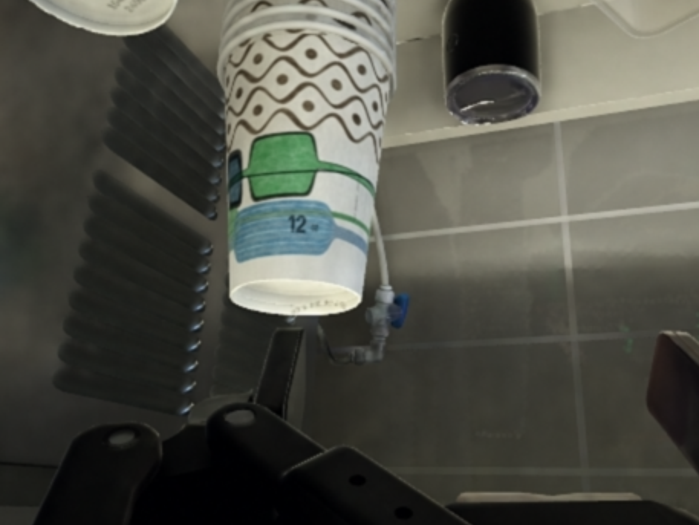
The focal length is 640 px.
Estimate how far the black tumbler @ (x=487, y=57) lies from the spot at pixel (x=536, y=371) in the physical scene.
roughly 25.7 centimeters
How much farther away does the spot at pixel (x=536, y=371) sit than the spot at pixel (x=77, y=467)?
roughly 41.2 centimeters
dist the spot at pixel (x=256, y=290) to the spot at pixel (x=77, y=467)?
roughly 21.3 centimeters
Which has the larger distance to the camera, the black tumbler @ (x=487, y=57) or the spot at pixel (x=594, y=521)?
the black tumbler @ (x=487, y=57)
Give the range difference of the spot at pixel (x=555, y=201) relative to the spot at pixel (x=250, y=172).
roughly 27.4 centimeters
